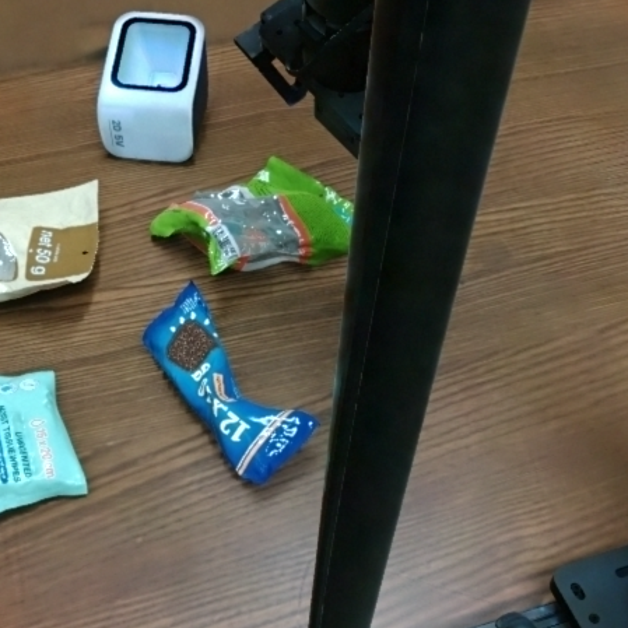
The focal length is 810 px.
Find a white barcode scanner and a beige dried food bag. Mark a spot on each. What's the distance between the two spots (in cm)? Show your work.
White barcode scanner: at (171, 94), depth ≈ 75.7 cm
Beige dried food bag: at (24, 239), depth ≈ 67.3 cm
Difference in the image plane ≈ 18.7 cm
Depth difference = 75.7 − 67.3 = 8.4 cm
Straight-line distance = √(difference in the image plane² + depth difference²) = √(18.7² + 8.4²) = 20.5 cm
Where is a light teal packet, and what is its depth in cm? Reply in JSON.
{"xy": [23, 456], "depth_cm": 53.6}
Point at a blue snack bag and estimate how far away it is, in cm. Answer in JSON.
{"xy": [235, 434], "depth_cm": 54.7}
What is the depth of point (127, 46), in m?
0.78
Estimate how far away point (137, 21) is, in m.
0.78
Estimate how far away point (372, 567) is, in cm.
25.3
